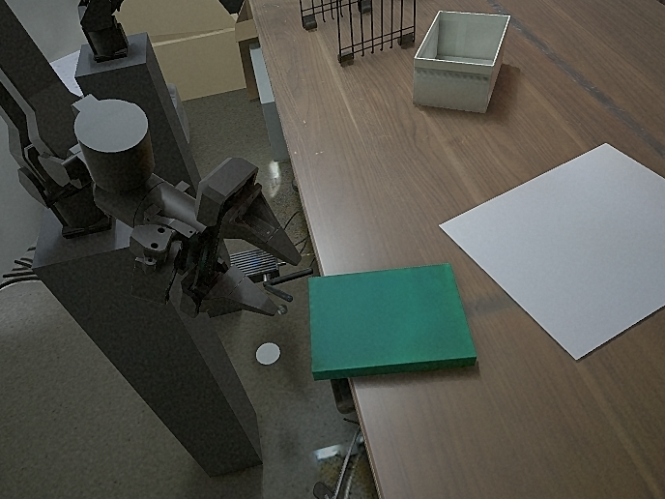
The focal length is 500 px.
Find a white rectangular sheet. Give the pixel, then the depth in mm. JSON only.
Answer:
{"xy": [582, 220], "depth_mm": 605}

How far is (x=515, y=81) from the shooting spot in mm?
814

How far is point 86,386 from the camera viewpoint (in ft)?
4.886

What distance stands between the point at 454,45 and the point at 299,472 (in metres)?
1.052

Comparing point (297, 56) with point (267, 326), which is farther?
point (267, 326)

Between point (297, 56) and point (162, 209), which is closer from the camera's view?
point (162, 209)

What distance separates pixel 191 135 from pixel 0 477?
4.984 ft

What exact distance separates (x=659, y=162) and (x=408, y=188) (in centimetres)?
32.6

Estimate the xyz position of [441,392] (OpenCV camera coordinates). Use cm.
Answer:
(10.4, 13.7, 48.0)

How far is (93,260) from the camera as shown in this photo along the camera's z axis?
650mm

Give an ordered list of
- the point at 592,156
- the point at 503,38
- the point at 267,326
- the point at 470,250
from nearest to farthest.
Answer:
the point at 470,250 → the point at 592,156 → the point at 503,38 → the point at 267,326

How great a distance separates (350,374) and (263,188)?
62.79 inches

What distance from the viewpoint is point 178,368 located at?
0.882 metres

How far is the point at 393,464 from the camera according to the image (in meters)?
0.440

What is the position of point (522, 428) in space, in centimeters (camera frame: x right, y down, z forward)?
(17.0, 16.1, 45.2)

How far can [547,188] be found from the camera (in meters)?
0.645

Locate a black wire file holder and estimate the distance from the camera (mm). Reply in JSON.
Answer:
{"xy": [344, 57], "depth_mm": 889}

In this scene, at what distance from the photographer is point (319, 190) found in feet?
2.241

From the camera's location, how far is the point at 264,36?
99.9cm
